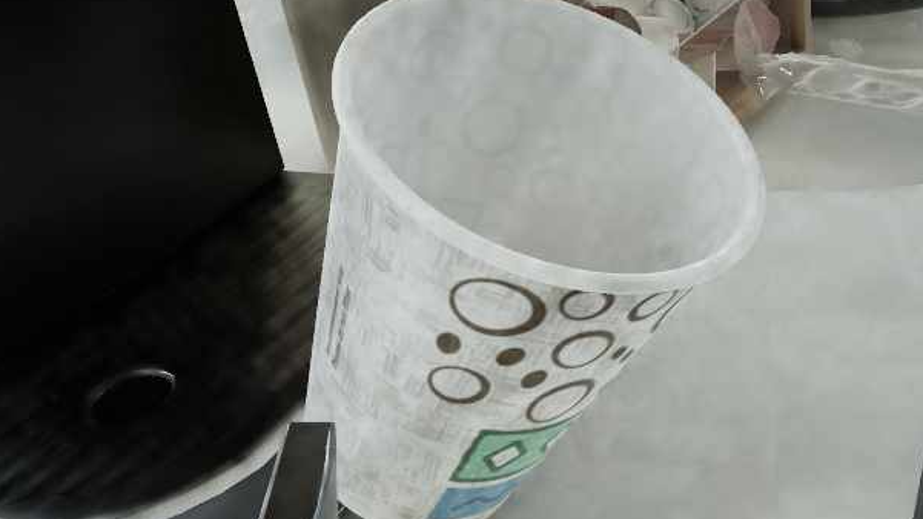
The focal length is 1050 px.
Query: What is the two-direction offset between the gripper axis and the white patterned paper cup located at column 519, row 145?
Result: left by 0.3 cm, up by 3.3 cm
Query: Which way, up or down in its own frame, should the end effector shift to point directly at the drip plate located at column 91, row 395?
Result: down
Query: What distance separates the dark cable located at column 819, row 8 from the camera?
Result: roughly 52.9 cm
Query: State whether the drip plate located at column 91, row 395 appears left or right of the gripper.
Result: left
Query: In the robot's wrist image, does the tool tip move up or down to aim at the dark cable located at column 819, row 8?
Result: up
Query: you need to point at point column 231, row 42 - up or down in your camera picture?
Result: up
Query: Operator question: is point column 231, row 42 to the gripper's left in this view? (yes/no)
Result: yes
